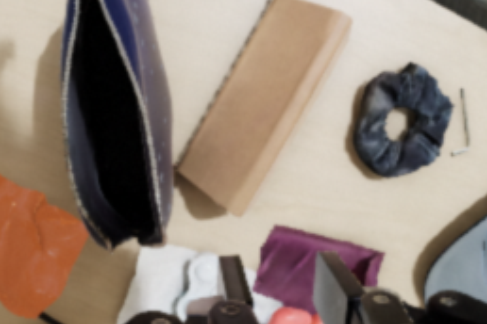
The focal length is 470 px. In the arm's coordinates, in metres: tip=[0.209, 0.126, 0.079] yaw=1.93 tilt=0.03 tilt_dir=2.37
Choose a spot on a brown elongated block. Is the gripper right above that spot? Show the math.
Brown elongated block: pixel (287, 66)
Spot straight below the gripper: (224, 176)
Error right in the picture: about 0.046 m
Error up in the picture: about 0.077 m
Picture right, in the arm's axes = (cos(yaw), sin(yaw)) = (cos(1.93), sin(1.93)) = (-0.352, 0.936)
Picture up, in the arm's axes = (-sin(yaw), cos(yaw)) = (-0.936, -0.352)
Move = error right * picture right + error up * picture up = 0.046 * (-0.352, 0.936) + 0.077 * (-0.936, -0.352) = (-0.088, 0.016) m
New position = tip + move = (0.209, 0.126) + (-0.088, 0.016) = (0.121, 0.142) m
Distance to move = sqrt((-0.088)^2 + 0.016^2) = 0.089 m
Lined up (within 0.02 m)? 0.089 >= 0.02, so no
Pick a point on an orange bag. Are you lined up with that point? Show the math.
Orange bag: pixel (25, 240)
Spot straight below the gripper: (224, 176)
Error right in the picture: about -0.150 m
Error up in the picture: about -0.049 m
Picture right, in the arm's axes = (cos(yaw), sin(yaw)) = (cos(1.93), sin(1.93)) = (-0.352, 0.936)
Picture up, in the arm's axes = (-sin(yaw), cos(yaw)) = (-0.936, -0.352)
Move = error right * picture right + error up * picture up = -0.150 * (-0.352, 0.936) + (-0.049) * (-0.936, -0.352) = (0.099, -0.123) m
New position = tip + move = (0.209, 0.126) + (0.099, -0.123) = (0.308, 0.003) m
Distance to move = sqrt(0.099^2 + (-0.123)^2) = 0.158 m
Lined up (within 0.02 m)? 0.158 >= 0.02, so no
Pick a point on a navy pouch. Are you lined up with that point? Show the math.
Navy pouch: pixel (97, 42)
Spot straight below the gripper: (224, 176)
Error right in the picture: about -0.093 m
Error up in the picture: about 0.098 m
Picture right, in the arm's axes = (cos(yaw), sin(yaw)) = (cos(1.93), sin(1.93)) = (-0.352, 0.936)
Picture up, in the arm's axes = (-sin(yaw), cos(yaw)) = (-0.936, -0.352)
Move = error right * picture right + error up * picture up = -0.093 * (-0.352, 0.936) + 0.098 * (-0.936, -0.352) = (-0.059, -0.122) m
New position = tip + move = (0.209, 0.126) + (-0.059, -0.122) = (0.150, 0.004) m
Distance to move = sqrt((-0.059)^2 + (-0.122)^2) = 0.136 m
Lined up (within 0.02 m)? 0.136 >= 0.02, so no
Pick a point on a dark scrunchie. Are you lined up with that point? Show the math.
Dark scrunchie: pixel (425, 149)
Spot straight below the gripper: (224, 176)
Error right in the picture: about 0.176 m
Error up in the picture: about 0.010 m
Picture right, in the arm's axes = (cos(yaw), sin(yaw)) = (cos(1.93), sin(1.93)) = (-0.352, 0.936)
Picture up, in the arm's axes = (-sin(yaw), cos(yaw)) = (-0.936, -0.352)
Move = error right * picture right + error up * picture up = 0.176 * (-0.352, 0.936) + 0.010 * (-0.936, -0.352) = (-0.071, 0.161) m
New position = tip + move = (0.209, 0.126) + (-0.071, 0.161) = (0.138, 0.287) m
Distance to move = sqrt((-0.071)^2 + 0.161^2) = 0.176 m
Lined up (within 0.02 m)? 0.176 >= 0.02, so no
